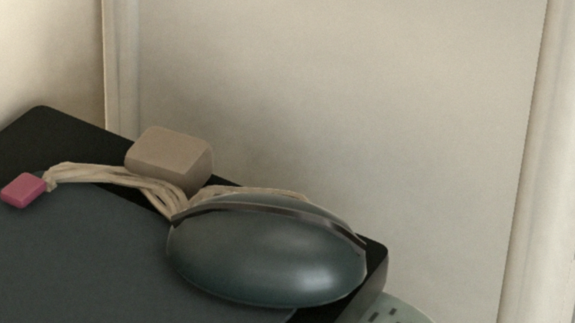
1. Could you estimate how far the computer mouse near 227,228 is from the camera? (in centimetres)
81.5
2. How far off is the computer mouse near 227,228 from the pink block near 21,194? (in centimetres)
12.1
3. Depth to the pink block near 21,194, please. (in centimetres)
87.0
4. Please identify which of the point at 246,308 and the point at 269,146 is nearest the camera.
point at 246,308
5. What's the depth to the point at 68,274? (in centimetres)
83.4
